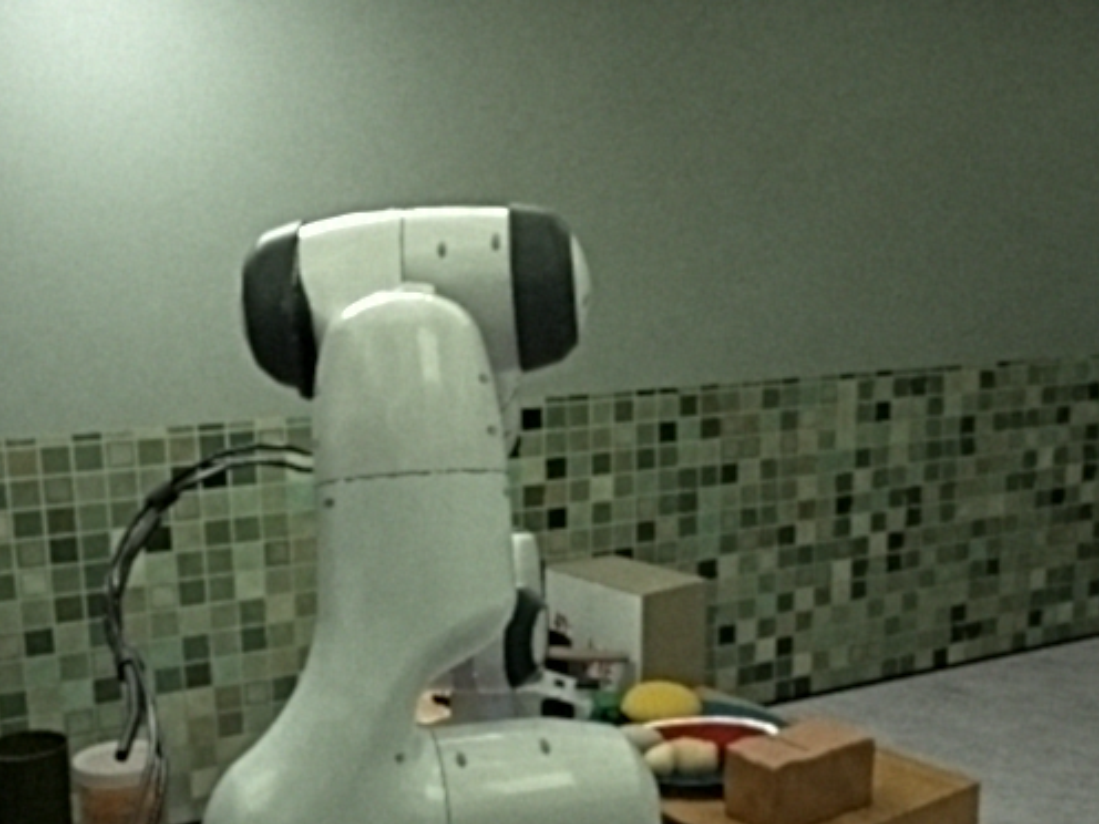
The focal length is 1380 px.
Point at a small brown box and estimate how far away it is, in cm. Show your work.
Position in the image: (792, 783)
Edge pixels: (724, 799), (875, 756)
Size in the image = √((875 − 724)² + (799 − 756)²) = 157 px
Real size ≈ 15.5 cm
Distance = focal length × real size / size in the image = 1380 × 15.5 / 157 = 136.2 cm
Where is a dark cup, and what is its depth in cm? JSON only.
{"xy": [23, 794], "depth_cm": 139.9}
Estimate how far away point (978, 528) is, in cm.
216.9
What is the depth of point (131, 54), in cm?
146.1
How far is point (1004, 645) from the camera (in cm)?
224.5
